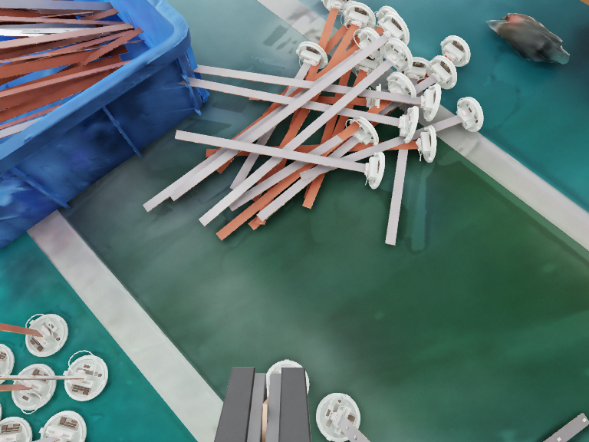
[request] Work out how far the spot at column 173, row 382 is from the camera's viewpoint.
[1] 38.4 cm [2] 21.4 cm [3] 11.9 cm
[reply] 1
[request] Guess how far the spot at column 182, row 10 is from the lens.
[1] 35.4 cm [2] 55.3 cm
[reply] 2
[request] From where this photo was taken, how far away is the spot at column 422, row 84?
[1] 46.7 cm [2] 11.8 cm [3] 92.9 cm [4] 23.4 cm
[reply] 1
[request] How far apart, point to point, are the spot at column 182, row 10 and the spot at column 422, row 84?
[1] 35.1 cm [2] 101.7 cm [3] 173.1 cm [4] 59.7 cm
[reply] 1
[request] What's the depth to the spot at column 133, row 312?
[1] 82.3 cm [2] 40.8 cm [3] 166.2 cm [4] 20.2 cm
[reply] 2
